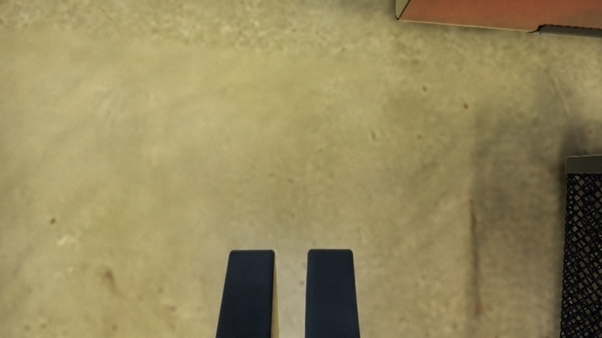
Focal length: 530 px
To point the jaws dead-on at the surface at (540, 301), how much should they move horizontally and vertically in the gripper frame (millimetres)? Right: 99 millimetres, then down: 97 millimetres
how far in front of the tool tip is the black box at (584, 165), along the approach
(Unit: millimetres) 108 millimetres
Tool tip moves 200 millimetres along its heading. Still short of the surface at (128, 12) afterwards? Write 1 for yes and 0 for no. 0
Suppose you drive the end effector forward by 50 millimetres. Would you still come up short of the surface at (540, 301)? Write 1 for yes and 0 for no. 1
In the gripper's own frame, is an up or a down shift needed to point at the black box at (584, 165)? Down
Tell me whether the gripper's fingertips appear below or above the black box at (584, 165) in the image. Below
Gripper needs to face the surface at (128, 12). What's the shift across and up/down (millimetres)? Left: 76 millimetres, then up: 7 millimetres
